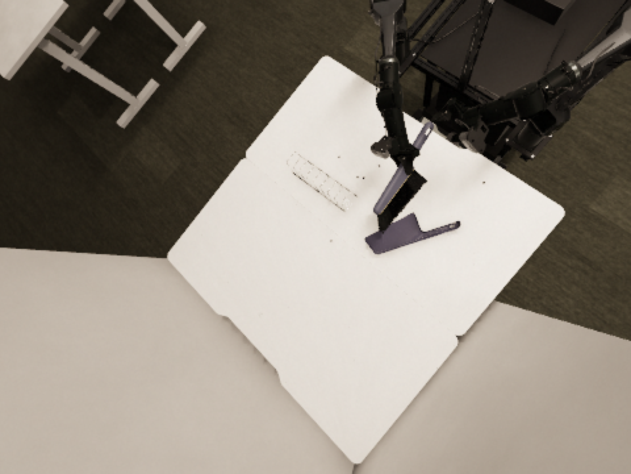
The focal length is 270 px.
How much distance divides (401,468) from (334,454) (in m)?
0.38

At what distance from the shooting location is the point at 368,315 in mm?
1036

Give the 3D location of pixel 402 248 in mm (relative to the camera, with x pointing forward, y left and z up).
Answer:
(1026, -350, -44)

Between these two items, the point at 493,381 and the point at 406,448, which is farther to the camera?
the point at 406,448

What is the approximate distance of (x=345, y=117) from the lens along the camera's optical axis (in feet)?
3.87

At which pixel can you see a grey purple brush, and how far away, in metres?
[398,191], 0.888 metres

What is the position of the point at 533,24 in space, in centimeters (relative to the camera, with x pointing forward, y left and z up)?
(96.0, -85.9, 83.5)

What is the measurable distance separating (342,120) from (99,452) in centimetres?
123.1

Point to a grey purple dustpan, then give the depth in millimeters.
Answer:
[409, 233], 1021 millimeters

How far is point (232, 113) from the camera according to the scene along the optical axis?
7.619 feet

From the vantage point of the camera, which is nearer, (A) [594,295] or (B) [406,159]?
(B) [406,159]

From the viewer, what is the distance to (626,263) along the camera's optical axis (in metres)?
1.31

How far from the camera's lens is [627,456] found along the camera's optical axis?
25.2 cm

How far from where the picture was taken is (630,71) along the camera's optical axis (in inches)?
55.73

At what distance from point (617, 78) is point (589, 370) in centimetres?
215.1

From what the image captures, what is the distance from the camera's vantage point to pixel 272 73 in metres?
2.25

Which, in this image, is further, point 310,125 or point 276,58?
point 276,58

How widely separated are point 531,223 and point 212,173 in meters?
2.17

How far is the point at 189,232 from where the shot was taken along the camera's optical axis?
4.457ft
